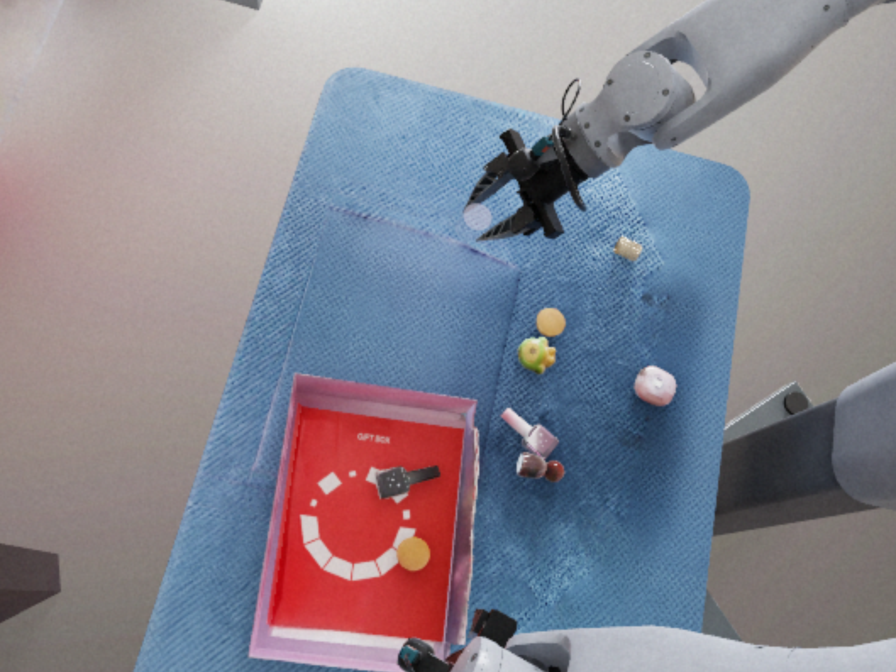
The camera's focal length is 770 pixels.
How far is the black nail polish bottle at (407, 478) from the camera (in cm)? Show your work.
Physical size ≈ 8.1 cm
Edge pixels: (376, 486), (440, 470)
Apparent size = √((440 - 376)² + (486 - 470)²) = 66 px
Distance from the camera = focal length × physical size / apparent size = 770 × 8.1 / 66 = 94.5 cm
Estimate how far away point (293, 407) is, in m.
0.96
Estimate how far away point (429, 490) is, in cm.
95.8
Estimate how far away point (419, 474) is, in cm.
94.2
